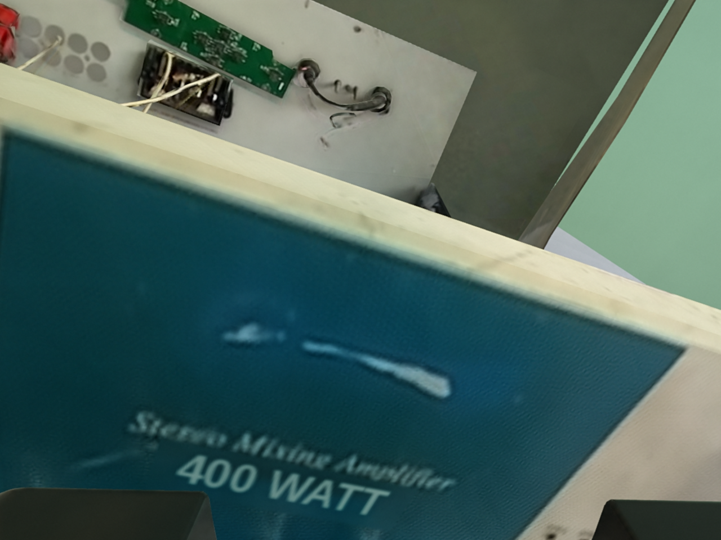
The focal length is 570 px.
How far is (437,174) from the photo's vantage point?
0.566 metres

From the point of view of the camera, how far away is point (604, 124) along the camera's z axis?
403 millimetres

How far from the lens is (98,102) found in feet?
0.315

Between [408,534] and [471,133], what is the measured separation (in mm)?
453

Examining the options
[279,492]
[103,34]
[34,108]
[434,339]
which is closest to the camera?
[34,108]

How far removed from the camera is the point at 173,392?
113 millimetres

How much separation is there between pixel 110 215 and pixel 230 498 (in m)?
0.074

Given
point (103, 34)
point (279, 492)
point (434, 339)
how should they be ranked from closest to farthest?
point (434, 339), point (279, 492), point (103, 34)

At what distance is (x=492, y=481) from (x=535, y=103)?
1.440ft

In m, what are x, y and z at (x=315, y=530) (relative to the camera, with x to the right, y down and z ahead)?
(-0.011, 0.064, 0.140)

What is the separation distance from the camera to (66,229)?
92 millimetres

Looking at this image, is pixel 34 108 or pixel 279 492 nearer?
pixel 34 108

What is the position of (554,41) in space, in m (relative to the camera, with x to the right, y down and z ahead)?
(0.167, -0.197, 0.492)

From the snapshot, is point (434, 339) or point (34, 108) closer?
point (34, 108)

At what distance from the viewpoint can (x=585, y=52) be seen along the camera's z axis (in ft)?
1.571

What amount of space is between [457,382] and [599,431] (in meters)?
0.039

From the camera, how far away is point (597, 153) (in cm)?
37.5

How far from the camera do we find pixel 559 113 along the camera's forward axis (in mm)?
498

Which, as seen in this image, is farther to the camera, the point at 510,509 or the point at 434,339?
the point at 510,509

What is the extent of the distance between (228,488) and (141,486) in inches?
0.75

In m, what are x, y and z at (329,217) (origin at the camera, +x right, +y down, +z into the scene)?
(-0.005, -0.009, 0.097)

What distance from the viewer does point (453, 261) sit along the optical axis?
4.06 inches

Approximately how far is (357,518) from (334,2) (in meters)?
0.577
